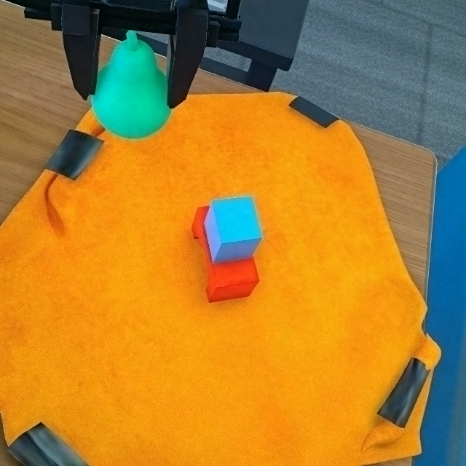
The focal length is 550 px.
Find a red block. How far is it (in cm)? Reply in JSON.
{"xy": [222, 275], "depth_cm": 34.5}
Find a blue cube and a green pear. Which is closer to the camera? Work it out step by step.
Blue cube: at (232, 224), depth ≈ 32.9 cm
Green pear: at (126, 105), depth ≈ 26.7 cm
Compare the depths: 26.7 < 32.9
Answer: green pear
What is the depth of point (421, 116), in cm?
147.2
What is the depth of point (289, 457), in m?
0.332
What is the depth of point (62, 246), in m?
0.363
